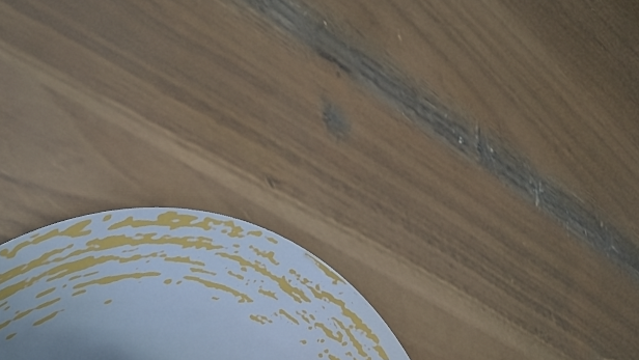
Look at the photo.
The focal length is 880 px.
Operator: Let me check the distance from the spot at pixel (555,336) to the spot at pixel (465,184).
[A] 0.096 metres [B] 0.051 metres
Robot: [A]
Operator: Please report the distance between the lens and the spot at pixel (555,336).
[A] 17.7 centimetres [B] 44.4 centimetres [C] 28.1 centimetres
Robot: [B]
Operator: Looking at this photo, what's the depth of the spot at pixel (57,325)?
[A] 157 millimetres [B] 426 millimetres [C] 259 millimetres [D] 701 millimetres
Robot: [C]
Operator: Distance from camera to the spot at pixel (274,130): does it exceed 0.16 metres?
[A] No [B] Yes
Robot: [B]
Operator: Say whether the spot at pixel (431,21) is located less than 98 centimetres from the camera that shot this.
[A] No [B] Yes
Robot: [B]
